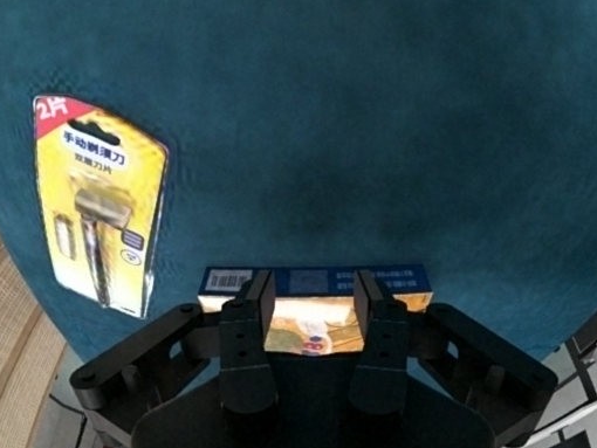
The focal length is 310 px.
From the hand's current position, the razor at (109,202) is to the left.
Only counting the approach direction, the point at (55,247) is forward of the fingertip plane by 4 centimetres.
To line up with the point at (350,338), the gripper must shift right.
Measured sideways from the fingers, the position of the point at (55,247) is 21 centimetres left.
Lining my fingers up with the point at (59,152) takes a sideways move of 16 centimetres left.
The photo places the razor at (109,202) at a depth of 16 centimetres.
